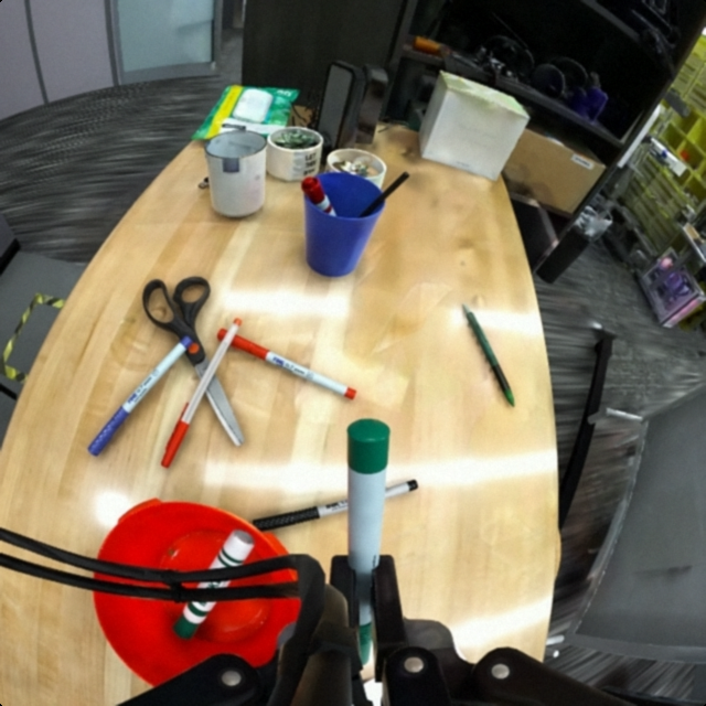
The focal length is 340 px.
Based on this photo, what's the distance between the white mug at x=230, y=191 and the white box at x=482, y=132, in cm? 44.6
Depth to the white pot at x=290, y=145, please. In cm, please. 42.5
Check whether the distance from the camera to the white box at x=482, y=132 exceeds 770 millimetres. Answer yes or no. no
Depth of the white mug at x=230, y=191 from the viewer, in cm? 35.2
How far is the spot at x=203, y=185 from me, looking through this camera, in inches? 16.2
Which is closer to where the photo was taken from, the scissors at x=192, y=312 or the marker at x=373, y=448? marker
